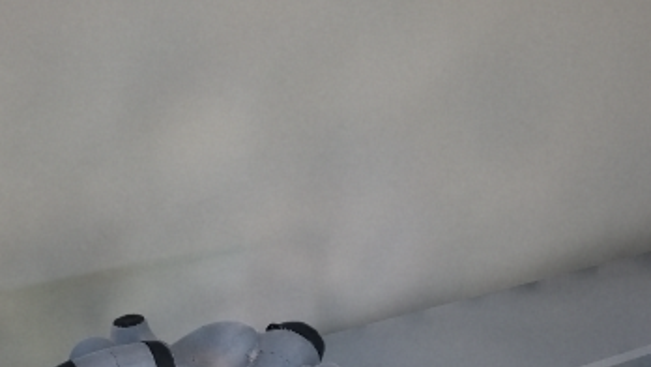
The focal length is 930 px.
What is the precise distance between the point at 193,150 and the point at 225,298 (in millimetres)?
473

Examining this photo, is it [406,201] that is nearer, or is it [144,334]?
[144,334]

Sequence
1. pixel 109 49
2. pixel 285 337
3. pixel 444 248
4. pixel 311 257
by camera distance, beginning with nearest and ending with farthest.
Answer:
pixel 285 337
pixel 109 49
pixel 311 257
pixel 444 248

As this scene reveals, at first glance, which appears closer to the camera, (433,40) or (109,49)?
(109,49)

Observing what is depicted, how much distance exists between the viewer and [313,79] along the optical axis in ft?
7.444

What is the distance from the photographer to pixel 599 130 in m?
2.841

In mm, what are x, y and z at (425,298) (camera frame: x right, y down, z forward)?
(308, 355, 2852)

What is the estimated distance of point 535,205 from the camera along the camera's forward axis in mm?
2875

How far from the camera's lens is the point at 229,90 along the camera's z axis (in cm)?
217.6

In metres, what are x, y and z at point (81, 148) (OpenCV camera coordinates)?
(-0.545, -0.077, 2.073)

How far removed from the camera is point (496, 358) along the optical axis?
2.698 m

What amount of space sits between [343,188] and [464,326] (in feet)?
2.160

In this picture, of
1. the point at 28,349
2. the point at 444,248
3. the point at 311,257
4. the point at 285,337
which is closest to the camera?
the point at 285,337

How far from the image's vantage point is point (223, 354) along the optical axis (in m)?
1.718

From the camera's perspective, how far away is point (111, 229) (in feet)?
7.251

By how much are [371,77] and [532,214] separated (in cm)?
83.9

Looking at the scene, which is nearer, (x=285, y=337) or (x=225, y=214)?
(x=285, y=337)

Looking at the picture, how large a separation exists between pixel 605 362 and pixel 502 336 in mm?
309

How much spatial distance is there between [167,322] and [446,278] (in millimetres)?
895

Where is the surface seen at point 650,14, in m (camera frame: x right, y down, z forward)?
(0.937, -0.488, 2.696)

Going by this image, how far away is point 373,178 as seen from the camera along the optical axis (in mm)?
2514

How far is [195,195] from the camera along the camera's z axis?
2.275 m

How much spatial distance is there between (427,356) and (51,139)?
1258 millimetres
